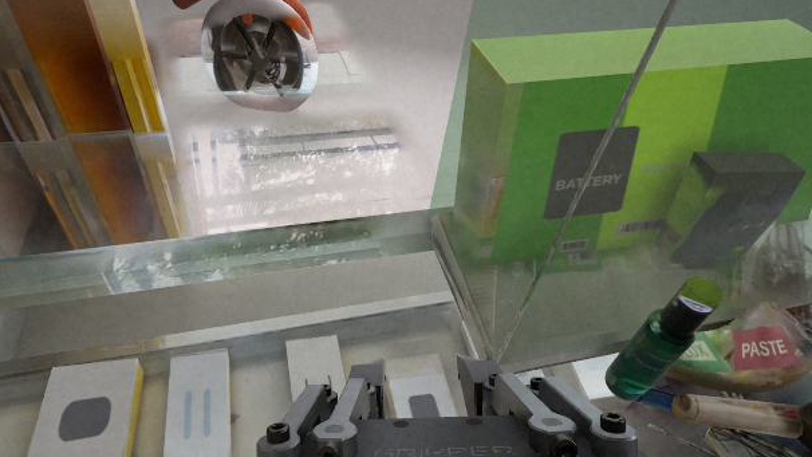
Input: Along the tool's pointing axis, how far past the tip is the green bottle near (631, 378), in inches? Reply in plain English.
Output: Projected onto the approach axis, the distance from the fingertips to the green bottle near (631, 378) comes to 6.3 inches.
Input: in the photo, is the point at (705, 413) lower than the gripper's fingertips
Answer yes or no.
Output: Yes.
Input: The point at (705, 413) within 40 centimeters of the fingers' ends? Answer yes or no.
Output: Yes
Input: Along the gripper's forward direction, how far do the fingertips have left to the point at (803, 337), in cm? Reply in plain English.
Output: Measured along the approach axis, the fingertips are short of the point at (803, 337) by 21.0 centimeters.
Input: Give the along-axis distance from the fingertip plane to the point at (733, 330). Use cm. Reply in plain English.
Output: For the fingertips to be even with the point at (733, 330), the arm must advance 20.1 centimeters.
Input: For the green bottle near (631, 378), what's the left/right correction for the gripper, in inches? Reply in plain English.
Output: The left/right displacement of the green bottle near (631, 378) relative to the tool tip is 7.0 inches to the right.
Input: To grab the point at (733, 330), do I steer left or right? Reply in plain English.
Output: Relative to the gripper, the point at (733, 330) is on the right.
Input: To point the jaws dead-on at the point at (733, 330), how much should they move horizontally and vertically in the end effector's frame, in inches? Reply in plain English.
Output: The alignment correction needed for the point at (733, 330) in the gripper frame is 11.2 inches to the right and 1.4 inches down.
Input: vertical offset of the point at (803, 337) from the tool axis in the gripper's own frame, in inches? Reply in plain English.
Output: The up/down offset of the point at (803, 337) from the tool axis, in the tool frame, is 1.7 inches down.
